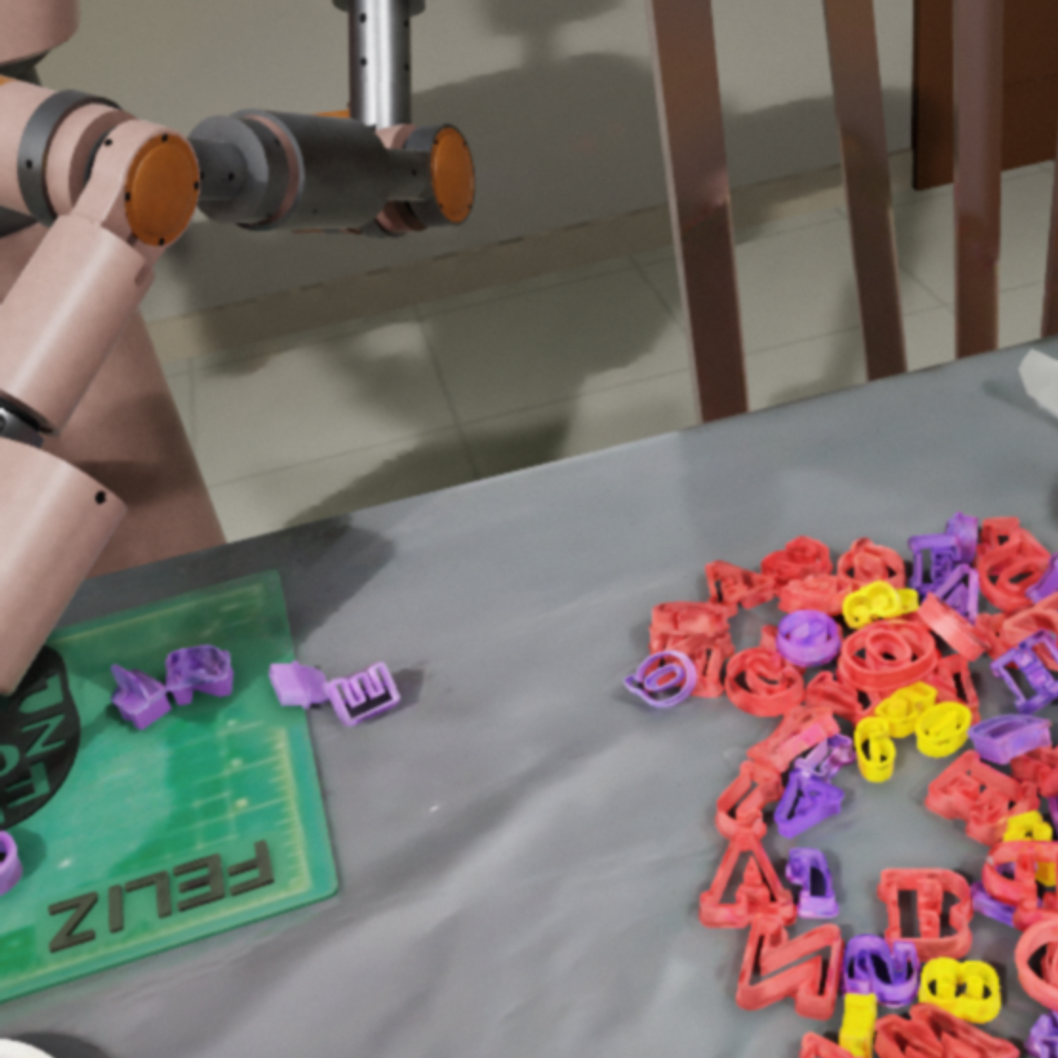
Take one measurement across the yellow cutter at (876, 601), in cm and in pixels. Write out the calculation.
Real size ≈ 2.4 cm
Edge pixels: (844, 614), (897, 594)
Size in pixels = sqrt((897 - 844)^2 + (614 - 594)^2) = 57 px
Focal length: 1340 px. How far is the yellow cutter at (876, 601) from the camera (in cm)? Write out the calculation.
Depth = focal length * real size / size in pixels = 1340 * 2.4 / 57 = 56.4 cm
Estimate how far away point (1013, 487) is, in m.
0.647
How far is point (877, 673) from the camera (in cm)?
52.9
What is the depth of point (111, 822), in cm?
54.1
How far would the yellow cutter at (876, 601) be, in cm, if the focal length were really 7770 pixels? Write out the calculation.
Depth = focal length * real size / size in pixels = 7770 * 2.4 / 57 = 327.2 cm
